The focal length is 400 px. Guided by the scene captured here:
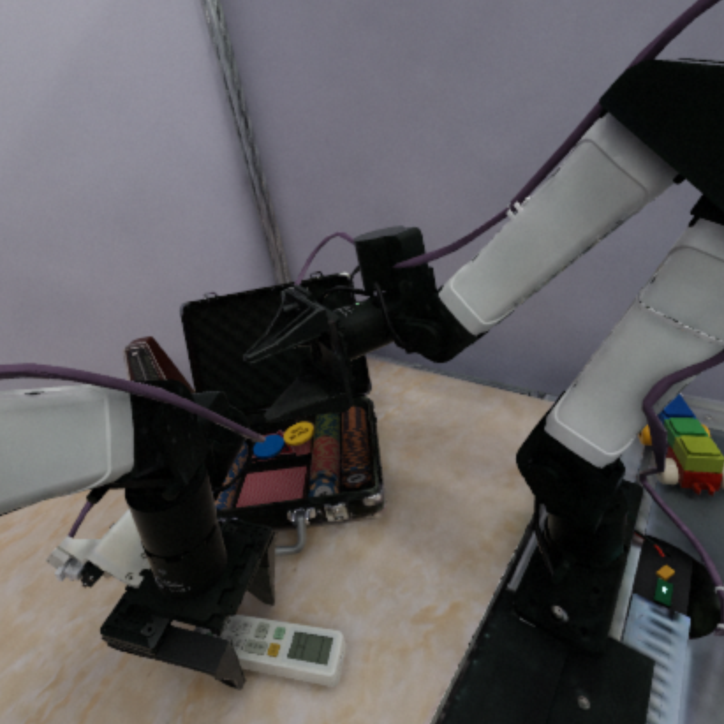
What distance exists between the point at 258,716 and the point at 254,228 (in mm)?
883

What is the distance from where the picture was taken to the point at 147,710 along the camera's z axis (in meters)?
0.36

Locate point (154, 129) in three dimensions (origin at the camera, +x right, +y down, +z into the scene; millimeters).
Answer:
(-409, -457, 727)

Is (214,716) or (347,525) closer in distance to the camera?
(214,716)

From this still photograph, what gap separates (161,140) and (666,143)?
2.761ft

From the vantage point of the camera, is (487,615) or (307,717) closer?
(307,717)

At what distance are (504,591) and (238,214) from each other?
0.87m

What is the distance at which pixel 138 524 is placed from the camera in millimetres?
279

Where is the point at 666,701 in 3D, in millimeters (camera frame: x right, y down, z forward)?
(220, 246, 320)

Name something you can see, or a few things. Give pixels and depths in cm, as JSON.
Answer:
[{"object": "colourful toy brick vehicle", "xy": [680, 474], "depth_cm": 46.1}]

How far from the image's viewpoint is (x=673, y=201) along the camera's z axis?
0.49 metres

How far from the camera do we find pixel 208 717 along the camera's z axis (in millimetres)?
352

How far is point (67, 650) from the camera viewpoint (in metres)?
0.42

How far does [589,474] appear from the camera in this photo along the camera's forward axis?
13.38 inches

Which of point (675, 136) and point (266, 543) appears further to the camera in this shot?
point (266, 543)

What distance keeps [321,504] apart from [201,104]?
0.83 m

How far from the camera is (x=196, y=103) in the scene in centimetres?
77.6

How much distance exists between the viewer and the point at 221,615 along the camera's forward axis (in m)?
0.32
